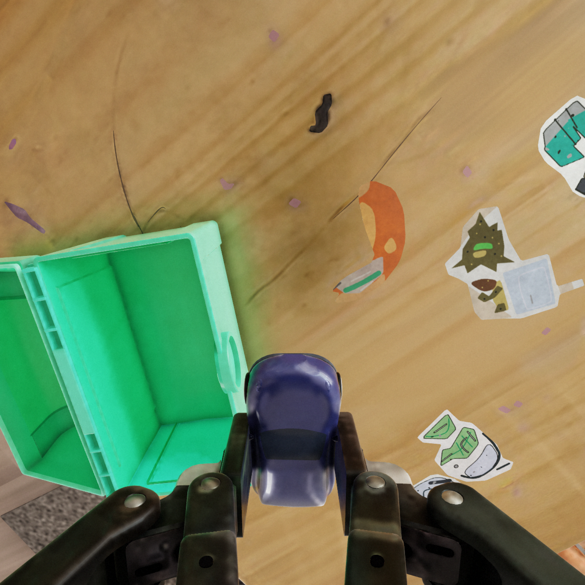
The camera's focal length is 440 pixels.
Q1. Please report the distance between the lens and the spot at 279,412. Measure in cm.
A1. 14.3 centimetres

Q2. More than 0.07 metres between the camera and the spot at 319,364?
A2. yes

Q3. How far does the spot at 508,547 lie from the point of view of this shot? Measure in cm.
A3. 9.6 centimetres

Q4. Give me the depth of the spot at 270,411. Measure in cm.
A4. 14.3 centimetres

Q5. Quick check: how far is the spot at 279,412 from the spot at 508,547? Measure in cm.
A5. 7.1 centimetres

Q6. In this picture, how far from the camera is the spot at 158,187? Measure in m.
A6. 0.247 metres

